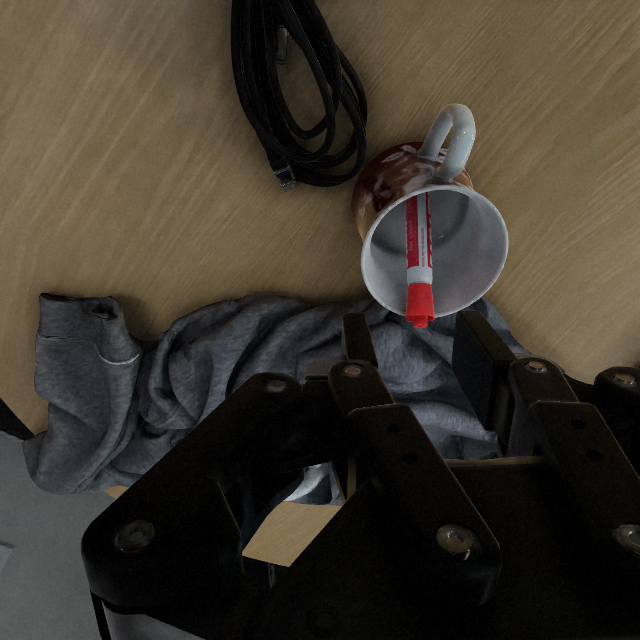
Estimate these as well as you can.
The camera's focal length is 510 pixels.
- Would the tool's pointing direction hit within 2 cm of the surface at (374, 284)? Reply YES or NO.
- NO
- Does the hand have to go higher or lower in its camera image to point at the black coiled cable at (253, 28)?
- Up
- How far should the end effector advance along its axis to be level with the black coiled cable (centimetres)?
- About 20.6 cm
- Measure the sideways offset of the black coiled cable from the jaws. Answer in centimetres.
- Left: 6.6 cm
- how far is the surface at (317, 474) off the gripper line vertically in the hand cam
Answer in centimetres.
- Down: 27.1 cm
- Estimate how far the surface at (317, 474) sits to the left or right of the gripper tips. Answer in centimetres.
- Left: 2.7 cm
- Is the surface at (430, 141) inside 50 cm of the manipulator's finger tips? Reply YES or NO.
- YES
